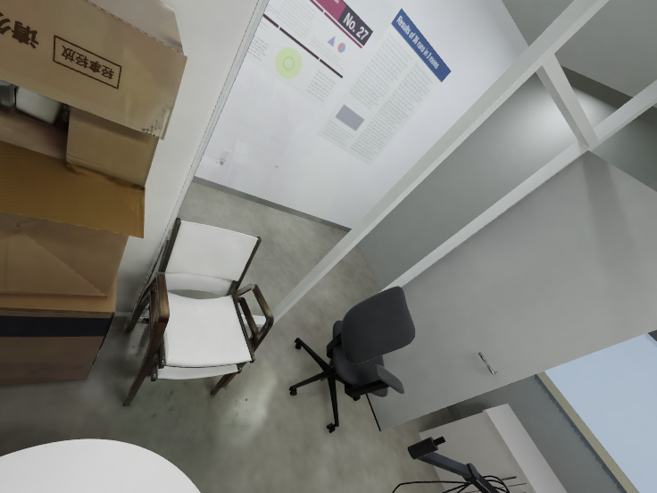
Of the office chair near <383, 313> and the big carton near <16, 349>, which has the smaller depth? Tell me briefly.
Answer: That would be the big carton.
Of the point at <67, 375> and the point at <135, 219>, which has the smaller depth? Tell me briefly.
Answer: That would be the point at <135, 219>.
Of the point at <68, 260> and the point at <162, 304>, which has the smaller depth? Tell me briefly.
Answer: That would be the point at <68, 260>.
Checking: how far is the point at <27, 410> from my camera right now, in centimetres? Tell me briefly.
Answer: The camera is 102.9 centimetres from the point at <27, 410>.
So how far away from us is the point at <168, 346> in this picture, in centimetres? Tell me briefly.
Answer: Close to 111.2 centimetres.
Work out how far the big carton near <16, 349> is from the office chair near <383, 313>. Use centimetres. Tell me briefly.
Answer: approx 174.6 centimetres
